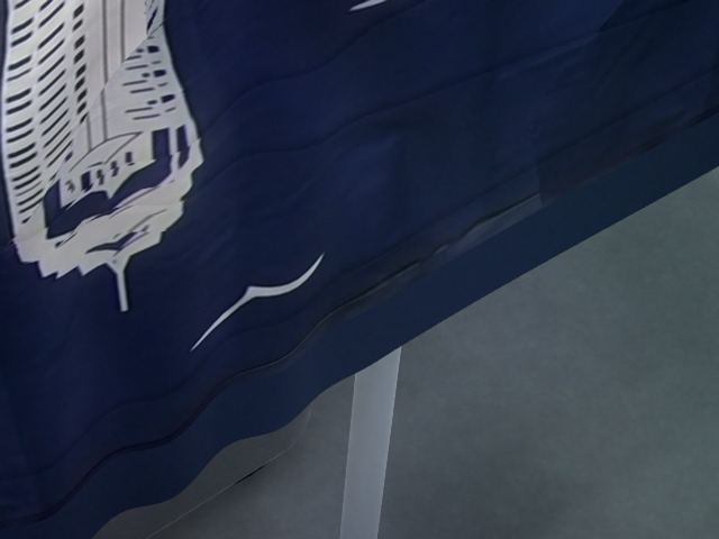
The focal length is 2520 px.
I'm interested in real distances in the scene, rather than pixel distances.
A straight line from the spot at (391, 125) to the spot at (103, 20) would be 0.34 meters long.
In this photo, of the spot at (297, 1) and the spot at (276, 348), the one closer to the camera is the spot at (297, 1).
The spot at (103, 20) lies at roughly 1.32 meters from the camera.
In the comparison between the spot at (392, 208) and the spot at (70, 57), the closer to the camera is the spot at (70, 57).
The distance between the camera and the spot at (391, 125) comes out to 1.62 meters.
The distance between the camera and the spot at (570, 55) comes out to 1.70 meters.
